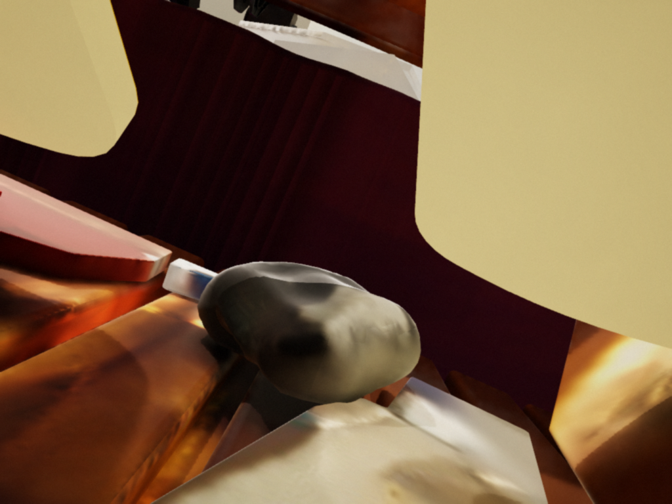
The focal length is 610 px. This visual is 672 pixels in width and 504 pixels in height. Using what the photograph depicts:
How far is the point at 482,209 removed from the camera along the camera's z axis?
183mm

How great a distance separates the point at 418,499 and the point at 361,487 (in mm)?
19

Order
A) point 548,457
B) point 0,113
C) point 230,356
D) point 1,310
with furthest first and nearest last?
point 548,457, point 230,356, point 0,113, point 1,310

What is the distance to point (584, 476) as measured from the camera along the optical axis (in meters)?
0.20

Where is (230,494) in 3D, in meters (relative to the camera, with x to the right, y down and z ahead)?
(-0.022, 0.051, 0.127)

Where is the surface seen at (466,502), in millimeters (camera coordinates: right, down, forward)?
(38, 73, 178)

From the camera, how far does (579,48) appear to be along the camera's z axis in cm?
12.6

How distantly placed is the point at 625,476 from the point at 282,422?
0.11m

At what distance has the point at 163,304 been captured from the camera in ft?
0.95

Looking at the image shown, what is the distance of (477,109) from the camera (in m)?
0.15

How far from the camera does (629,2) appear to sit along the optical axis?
11.4 cm

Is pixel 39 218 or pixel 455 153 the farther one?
pixel 39 218

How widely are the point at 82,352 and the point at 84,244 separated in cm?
9.8

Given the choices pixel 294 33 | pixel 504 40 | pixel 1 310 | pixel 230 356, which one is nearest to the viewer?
pixel 504 40

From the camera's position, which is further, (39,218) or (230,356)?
(39,218)

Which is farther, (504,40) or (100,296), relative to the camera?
(100,296)

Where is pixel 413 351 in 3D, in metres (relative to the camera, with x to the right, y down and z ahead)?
(0.031, 0.040, 0.243)

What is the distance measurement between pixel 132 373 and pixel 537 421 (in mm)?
313

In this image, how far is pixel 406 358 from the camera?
0.24 metres

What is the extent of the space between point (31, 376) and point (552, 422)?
192 mm

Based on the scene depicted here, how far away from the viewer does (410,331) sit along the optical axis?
0.24 metres

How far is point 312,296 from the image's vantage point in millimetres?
234

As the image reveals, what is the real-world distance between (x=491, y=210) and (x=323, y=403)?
3.47 inches
